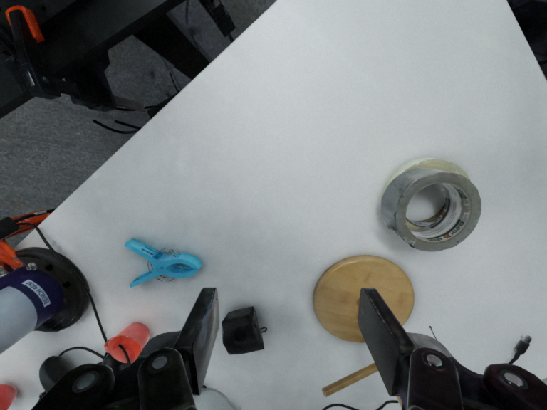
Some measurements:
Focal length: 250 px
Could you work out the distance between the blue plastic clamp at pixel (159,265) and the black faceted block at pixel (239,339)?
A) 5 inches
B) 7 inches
B)

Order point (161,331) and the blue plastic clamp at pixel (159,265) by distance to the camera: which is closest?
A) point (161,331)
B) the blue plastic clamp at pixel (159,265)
B)

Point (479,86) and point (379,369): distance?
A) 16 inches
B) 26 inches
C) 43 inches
A)

